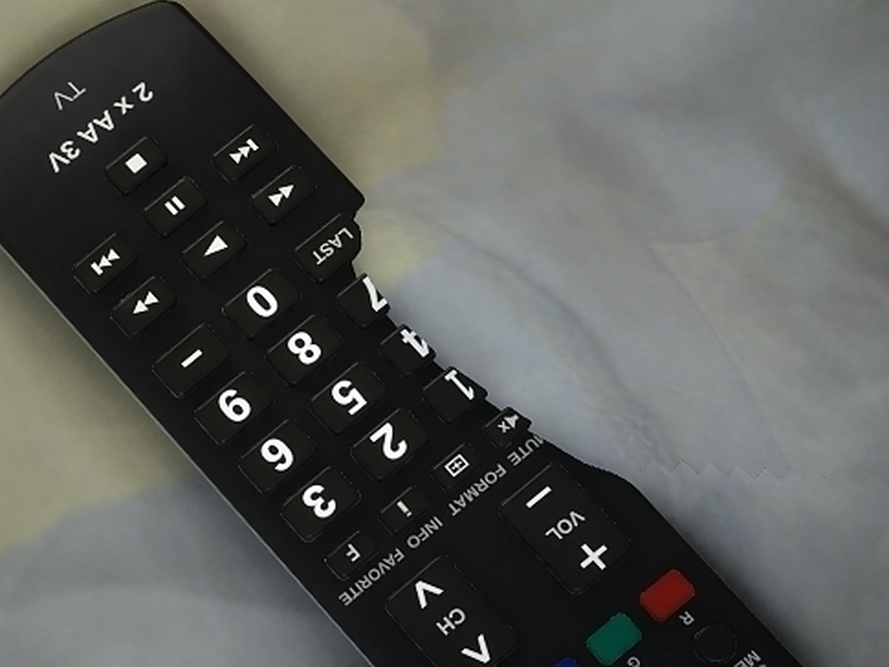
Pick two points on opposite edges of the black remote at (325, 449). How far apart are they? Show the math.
True size ~ 4.0 cm
Endpoints: (245, 525), (433, 350)
Apparent size = sqrt((433 - 245)**2 + (525 - 350)**2) = 257 px
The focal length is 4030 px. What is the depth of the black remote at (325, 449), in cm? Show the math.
Depth = focal length * true size / apparent size = 4030 * 4.0 / 257 = 62.7 cm
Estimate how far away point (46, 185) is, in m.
0.653
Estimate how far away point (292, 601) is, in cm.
64.5
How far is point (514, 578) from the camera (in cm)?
62.1
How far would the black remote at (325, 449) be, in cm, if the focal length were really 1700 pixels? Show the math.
Depth = focal length * true size / apparent size = 1700 * 4.0 / 257 = 26.5 cm
